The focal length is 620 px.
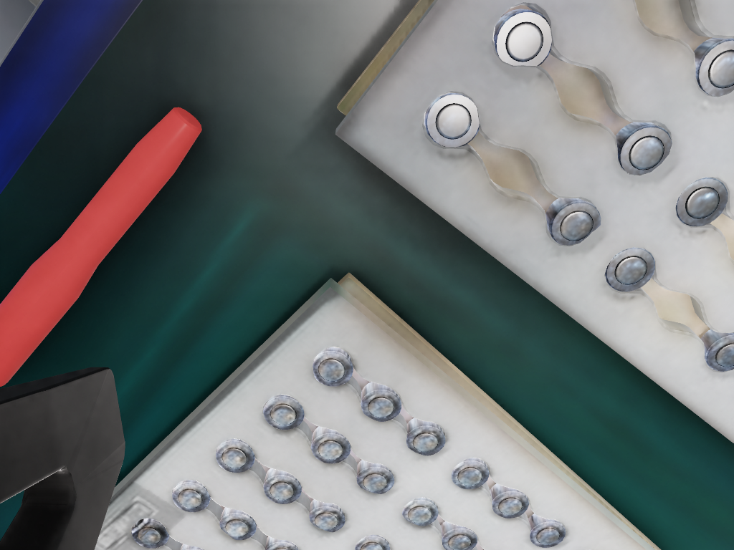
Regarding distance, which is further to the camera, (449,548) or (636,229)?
(449,548)

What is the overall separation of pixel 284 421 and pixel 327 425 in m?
0.013

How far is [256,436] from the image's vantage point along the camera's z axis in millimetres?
190

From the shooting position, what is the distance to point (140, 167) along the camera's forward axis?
154mm

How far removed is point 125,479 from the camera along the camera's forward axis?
201 mm

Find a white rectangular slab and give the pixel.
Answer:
(350, 314)

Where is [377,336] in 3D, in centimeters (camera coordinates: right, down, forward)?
(0.3, 1.7, 17.6)

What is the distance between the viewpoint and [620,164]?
142mm

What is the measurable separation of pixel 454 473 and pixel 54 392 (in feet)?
0.497

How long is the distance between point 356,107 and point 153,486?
138 millimetres

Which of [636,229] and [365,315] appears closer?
[636,229]

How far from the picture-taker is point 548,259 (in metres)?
0.151

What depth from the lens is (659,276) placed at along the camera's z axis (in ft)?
0.505

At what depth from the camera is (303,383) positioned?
182 millimetres

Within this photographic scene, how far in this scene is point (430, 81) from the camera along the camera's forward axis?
0.437ft

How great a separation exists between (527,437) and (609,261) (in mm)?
73

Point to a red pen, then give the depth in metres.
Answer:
(46,288), 0.164 metres

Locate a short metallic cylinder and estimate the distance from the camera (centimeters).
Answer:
(456, 114), 13.6 centimeters

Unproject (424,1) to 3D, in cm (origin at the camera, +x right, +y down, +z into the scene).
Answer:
(1.2, -5.8, 13.2)

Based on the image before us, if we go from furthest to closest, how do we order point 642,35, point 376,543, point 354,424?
point 376,543 > point 354,424 > point 642,35
